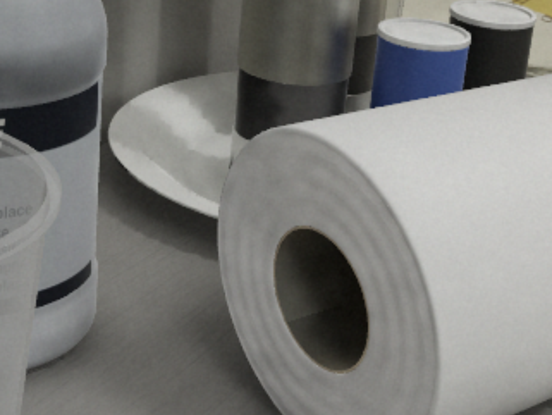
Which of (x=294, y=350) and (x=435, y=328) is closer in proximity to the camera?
(x=435, y=328)

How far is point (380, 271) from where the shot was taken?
448mm

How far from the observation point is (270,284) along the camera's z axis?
489 millimetres

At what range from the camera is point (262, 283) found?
492 mm

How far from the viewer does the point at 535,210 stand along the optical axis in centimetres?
47.2

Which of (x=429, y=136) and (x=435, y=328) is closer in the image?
(x=435, y=328)

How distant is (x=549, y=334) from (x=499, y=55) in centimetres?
22.0

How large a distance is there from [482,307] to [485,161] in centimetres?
5.2

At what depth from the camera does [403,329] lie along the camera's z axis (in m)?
0.446

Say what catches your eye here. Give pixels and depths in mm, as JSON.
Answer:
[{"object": "paper towel roll", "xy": [454, 200], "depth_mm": 454}]

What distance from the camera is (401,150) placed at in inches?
18.10

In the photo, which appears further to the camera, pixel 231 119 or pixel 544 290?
pixel 231 119

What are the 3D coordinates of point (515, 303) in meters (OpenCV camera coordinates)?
(0.075, 0.030, 0.458)

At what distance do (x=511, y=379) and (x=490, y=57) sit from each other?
0.233 m

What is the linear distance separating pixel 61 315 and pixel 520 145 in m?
0.169

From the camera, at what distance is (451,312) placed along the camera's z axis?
1.440ft

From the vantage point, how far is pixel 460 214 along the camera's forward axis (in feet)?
1.484

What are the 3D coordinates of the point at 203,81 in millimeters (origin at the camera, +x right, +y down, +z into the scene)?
(-38, -65, 771)
